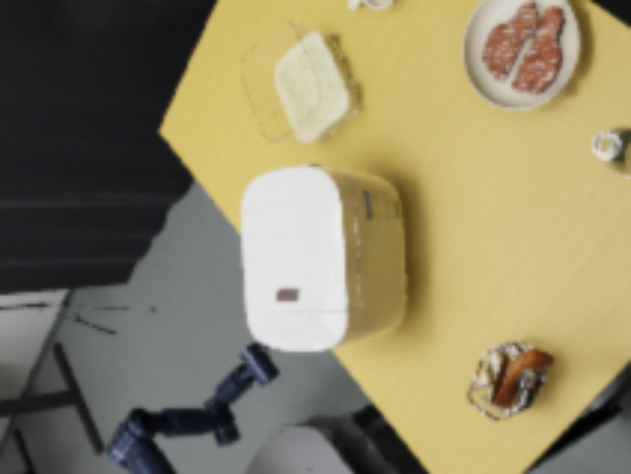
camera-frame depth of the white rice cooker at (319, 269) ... 1130 mm
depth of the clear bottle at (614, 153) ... 775 mm
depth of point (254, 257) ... 1239 mm
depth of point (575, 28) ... 1000 mm
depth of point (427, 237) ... 1219 mm
